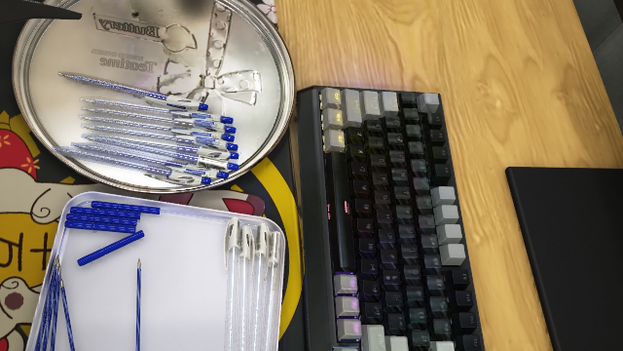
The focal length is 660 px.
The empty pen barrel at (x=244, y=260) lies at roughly 0.549 m from the camera.
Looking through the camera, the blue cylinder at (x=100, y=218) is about 0.538 m away.
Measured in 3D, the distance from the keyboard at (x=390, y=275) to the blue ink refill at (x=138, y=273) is 0.208 m.
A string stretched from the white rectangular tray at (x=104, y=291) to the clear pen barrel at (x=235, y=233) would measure 0.114 m.
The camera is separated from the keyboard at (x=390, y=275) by 0.554 m.
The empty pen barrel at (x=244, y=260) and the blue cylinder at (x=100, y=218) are 0.123 m apart.
